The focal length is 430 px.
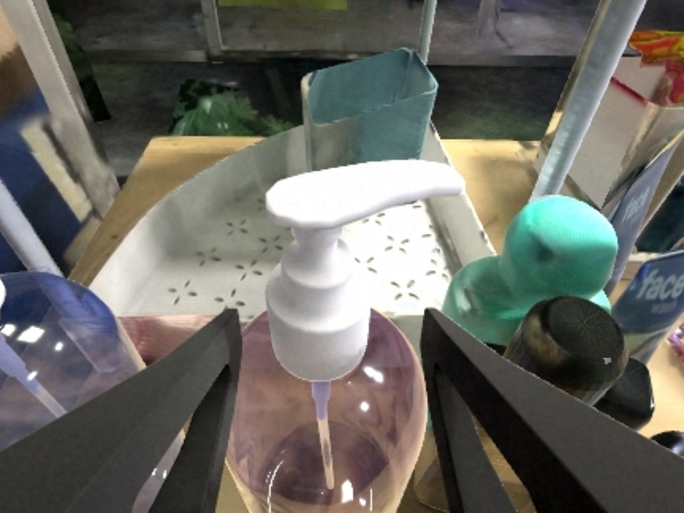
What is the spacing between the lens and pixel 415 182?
8.9 centimetres

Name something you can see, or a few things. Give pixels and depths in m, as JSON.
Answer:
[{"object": "small navy tube", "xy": [657, 301], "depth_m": 0.224}, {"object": "pink pump bottle", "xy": [312, 349], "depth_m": 0.102}]

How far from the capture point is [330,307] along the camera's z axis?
0.325ft

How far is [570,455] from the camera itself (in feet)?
0.18

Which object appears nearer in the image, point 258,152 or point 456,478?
point 456,478

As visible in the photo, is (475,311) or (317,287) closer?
(317,287)

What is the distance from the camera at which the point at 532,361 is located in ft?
0.42

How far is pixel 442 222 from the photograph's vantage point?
36.6 centimetres

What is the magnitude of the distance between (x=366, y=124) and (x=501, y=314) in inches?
7.14

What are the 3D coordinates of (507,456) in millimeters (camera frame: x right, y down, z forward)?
(25, 31, 68)

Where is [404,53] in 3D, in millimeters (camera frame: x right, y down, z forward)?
(56, -184, 379)

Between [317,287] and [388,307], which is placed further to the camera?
[388,307]

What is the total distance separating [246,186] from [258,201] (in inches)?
0.78

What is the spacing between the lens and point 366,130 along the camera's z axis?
0.30 m

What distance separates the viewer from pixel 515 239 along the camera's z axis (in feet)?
0.51

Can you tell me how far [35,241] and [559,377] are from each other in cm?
22.5

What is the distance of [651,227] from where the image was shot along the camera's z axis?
332mm
